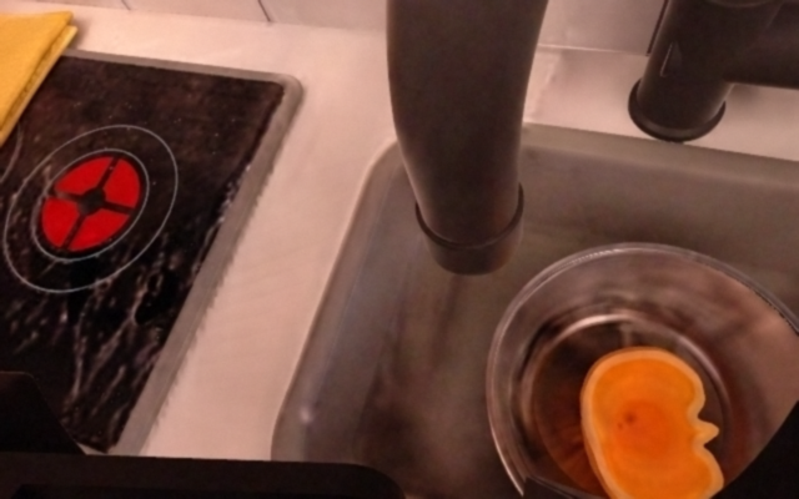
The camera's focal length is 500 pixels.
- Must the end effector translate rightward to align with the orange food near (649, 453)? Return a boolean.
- True
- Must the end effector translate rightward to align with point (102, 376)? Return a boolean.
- False
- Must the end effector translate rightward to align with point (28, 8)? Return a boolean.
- False
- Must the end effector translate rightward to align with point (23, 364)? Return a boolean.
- False
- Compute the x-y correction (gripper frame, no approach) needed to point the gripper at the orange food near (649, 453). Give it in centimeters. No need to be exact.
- 9 cm right, then 2 cm down.
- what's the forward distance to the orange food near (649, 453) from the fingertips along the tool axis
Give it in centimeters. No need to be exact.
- 3 cm.
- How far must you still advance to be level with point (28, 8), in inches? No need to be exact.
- 10 in.
